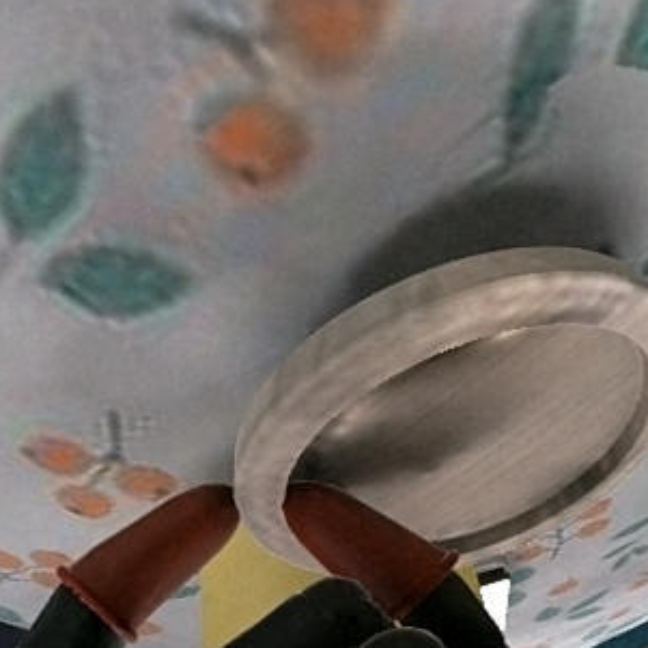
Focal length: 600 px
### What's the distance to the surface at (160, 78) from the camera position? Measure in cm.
10.5 centimeters, roughly.

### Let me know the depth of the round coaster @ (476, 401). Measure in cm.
11.4 centimeters from the camera.

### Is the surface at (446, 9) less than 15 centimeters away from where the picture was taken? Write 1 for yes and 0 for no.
1

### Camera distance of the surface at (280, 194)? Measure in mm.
Its depth is about 127 millimeters.

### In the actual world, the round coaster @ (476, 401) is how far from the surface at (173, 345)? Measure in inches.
It comes to 3.1 inches.

